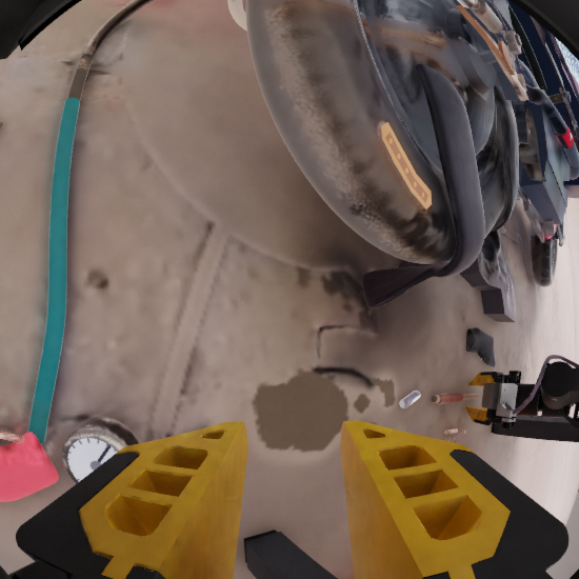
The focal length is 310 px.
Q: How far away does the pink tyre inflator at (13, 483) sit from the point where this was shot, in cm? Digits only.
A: 13.8
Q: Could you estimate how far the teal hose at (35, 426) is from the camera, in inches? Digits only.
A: 6.5
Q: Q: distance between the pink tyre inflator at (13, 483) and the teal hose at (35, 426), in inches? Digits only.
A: 2.1
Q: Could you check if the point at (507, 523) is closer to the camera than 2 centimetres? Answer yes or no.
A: No
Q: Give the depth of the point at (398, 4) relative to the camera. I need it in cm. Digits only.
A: 15.0
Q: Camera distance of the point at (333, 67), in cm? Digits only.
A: 13.6
